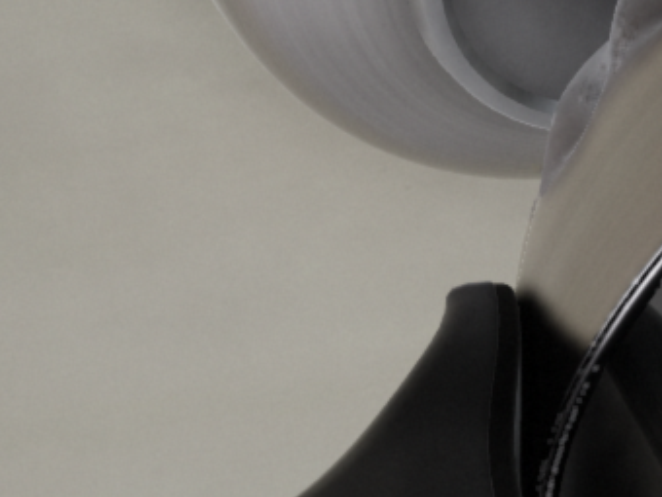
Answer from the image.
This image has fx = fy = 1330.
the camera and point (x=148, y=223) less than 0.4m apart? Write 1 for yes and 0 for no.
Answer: 1
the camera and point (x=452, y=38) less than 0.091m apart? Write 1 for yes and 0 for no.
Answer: 0
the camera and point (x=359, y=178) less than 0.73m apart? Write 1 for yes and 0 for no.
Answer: 1
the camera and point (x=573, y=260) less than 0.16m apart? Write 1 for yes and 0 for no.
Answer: 1
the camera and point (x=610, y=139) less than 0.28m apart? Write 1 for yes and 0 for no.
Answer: 1
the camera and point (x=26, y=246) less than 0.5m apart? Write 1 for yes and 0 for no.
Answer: 1
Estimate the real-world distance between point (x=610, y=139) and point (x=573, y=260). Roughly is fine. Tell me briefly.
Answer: roughly 0.01m
